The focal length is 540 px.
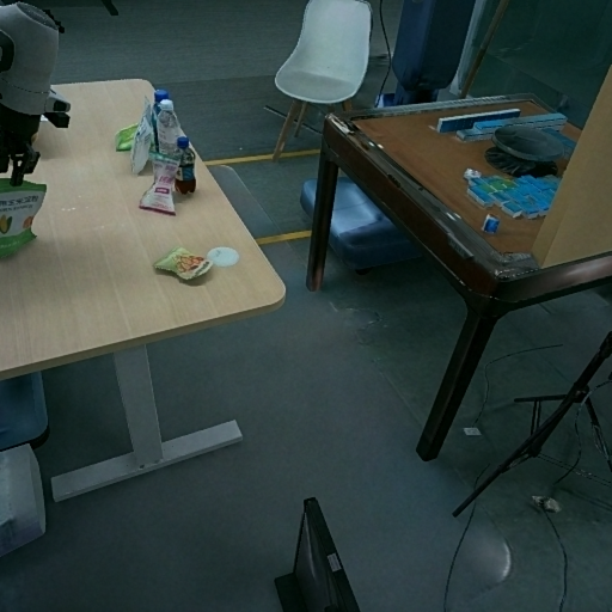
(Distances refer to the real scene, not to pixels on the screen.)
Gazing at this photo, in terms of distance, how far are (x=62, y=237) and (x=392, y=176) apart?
91.3cm

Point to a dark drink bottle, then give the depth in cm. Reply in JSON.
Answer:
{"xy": [181, 179], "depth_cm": 146.5}

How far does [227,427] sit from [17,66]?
1.190 metres

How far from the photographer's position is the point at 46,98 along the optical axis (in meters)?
1.056

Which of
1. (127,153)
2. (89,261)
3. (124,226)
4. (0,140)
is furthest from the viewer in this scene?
(127,153)

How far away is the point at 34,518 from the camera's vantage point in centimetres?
142.7

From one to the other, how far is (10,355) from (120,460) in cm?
74.5

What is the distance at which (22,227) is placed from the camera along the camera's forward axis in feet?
4.057

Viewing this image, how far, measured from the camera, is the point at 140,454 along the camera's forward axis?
1624mm

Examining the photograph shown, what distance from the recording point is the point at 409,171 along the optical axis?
5.432ft

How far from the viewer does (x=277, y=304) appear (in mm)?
1213

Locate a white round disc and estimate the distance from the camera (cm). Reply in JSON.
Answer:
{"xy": [230, 259], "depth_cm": 130.0}

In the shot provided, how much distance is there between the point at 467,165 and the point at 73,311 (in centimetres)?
124.4

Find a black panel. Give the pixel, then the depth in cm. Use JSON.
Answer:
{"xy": [311, 576], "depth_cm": 130.4}

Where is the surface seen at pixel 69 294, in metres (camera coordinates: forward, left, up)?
(1.166, 0.507, 0.024)

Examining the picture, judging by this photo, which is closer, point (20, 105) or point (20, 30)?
point (20, 30)

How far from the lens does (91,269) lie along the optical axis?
4.049 ft

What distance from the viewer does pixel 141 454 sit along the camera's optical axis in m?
1.626

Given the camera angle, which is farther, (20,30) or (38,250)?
(38,250)

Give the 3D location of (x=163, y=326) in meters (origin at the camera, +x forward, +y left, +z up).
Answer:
(1.118, 0.294, -0.043)
